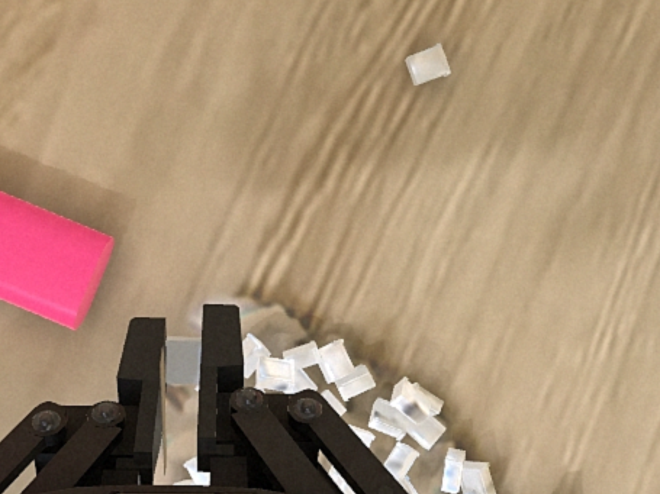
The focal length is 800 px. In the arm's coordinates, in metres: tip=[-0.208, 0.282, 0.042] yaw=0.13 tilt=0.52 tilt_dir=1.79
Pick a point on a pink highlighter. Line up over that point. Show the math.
Pink highlighter: pixel (22, 247)
Going straight down, the gripper lands at: (203, 307)
Error right in the image ≈ -0.045 m
Error up in the image ≈ 0.017 m
Image right, in the arm's axes = (cos(yaw), sin(yaw)) = (cos(0.13), sin(0.13)) = (0.992, 0.130)
Image up, in the arm's axes = (-sin(yaw), cos(yaw)) = (-0.130, 0.992)
Move = error right × image right + error up × image up = -0.045 × (0.992, 0.130) + 0.017 × (-0.130, 0.992) = (-0.047, 0.011) m
Target = tip + move = (-0.208, 0.282) + (-0.047, 0.011) = (-0.255, 0.293) m
Distance to move = √((-0.047)² + 0.011²) = 0.048 m
Lined up before moving (within 0.02 m)? 0.048 ≥ 0.02, so no
